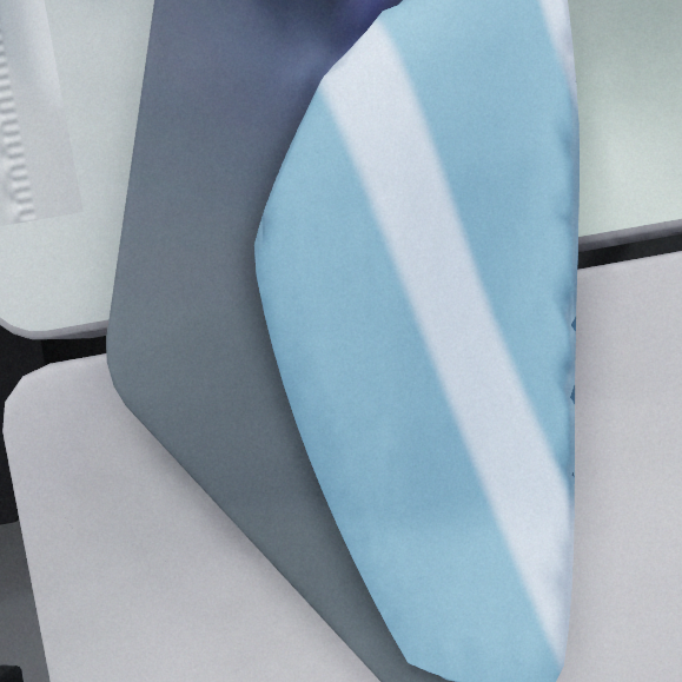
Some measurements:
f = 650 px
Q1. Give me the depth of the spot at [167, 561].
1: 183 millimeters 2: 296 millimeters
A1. 1

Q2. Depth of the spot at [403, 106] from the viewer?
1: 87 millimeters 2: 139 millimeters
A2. 2

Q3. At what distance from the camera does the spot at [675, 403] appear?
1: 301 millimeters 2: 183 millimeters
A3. 2

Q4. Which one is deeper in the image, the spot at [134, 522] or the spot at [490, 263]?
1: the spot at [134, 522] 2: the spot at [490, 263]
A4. 1

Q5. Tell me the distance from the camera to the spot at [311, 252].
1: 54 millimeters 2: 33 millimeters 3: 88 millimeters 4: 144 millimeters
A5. 4

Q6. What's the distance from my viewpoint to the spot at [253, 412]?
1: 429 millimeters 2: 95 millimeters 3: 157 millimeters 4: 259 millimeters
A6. 3

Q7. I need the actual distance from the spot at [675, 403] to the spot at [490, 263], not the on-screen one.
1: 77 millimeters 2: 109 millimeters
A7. 1

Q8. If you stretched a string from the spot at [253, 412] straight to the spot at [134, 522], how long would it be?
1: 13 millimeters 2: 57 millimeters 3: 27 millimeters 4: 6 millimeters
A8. 2

